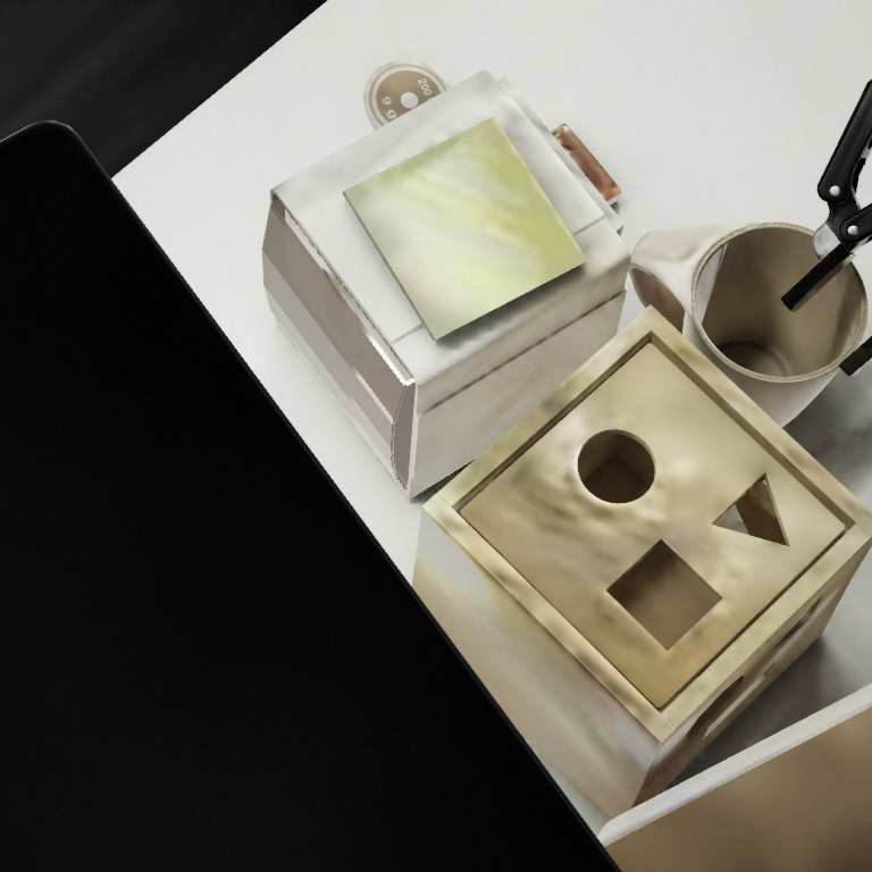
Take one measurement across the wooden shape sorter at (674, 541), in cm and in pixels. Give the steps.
Real span ≈ 11.8 cm
Endpoints: (556, 425), (753, 619)
Span in pixels = √((753 - 556)² + (619 - 425)²) = 276 px
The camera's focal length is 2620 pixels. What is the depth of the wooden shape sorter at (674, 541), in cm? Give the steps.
Depth = focal length × real span / span in pixels = 2620 × 11.8 / 276 = 112.0 cm
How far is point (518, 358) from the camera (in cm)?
116.3
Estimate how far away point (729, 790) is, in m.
1.058
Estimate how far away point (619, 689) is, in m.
1.069
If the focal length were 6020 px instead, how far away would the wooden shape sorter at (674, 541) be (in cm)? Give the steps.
Depth = focal length × real span / span in pixels = 6020 × 11.8 / 276 = 257.4 cm
